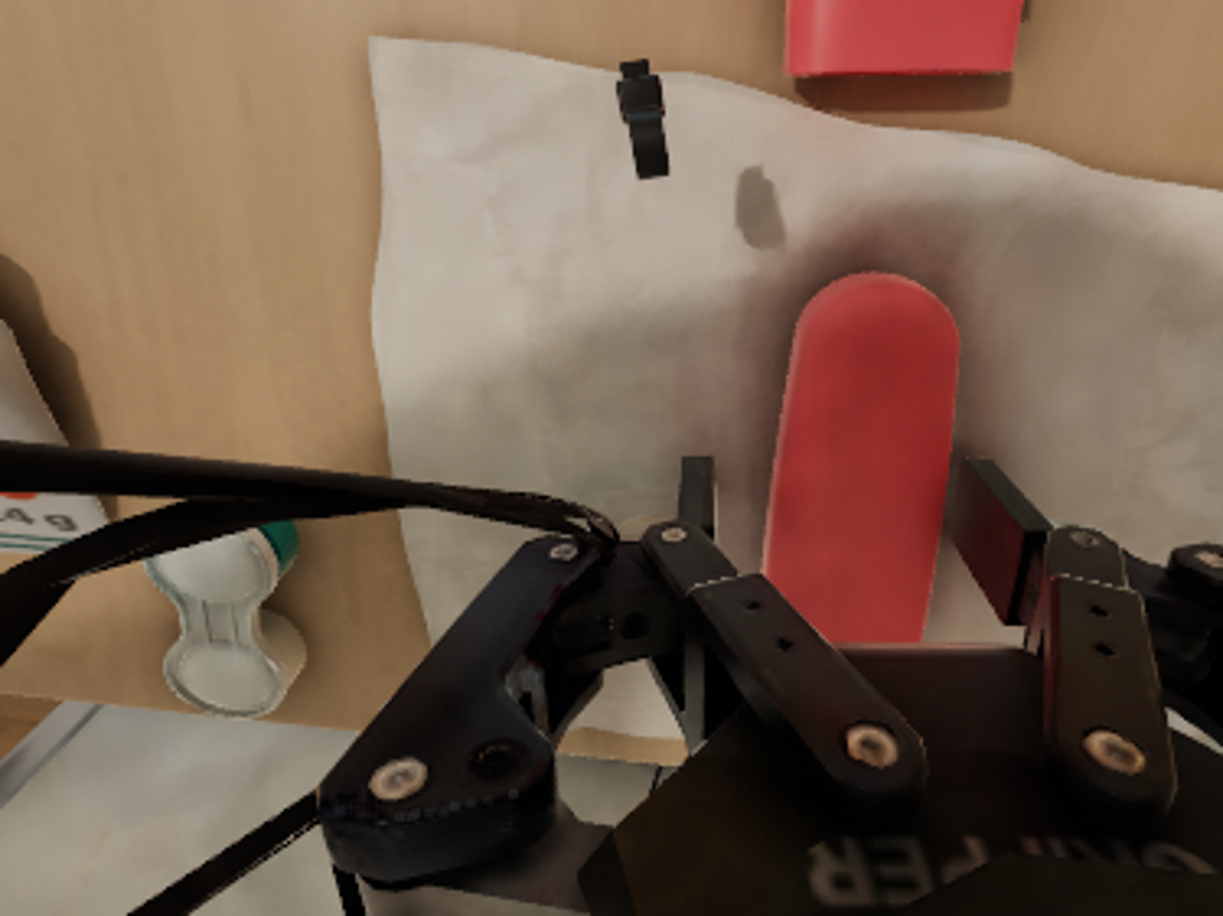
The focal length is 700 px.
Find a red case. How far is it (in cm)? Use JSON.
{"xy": [865, 337], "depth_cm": 13.9}
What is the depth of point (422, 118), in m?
0.135
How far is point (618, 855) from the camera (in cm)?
6.8
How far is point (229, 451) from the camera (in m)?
0.171
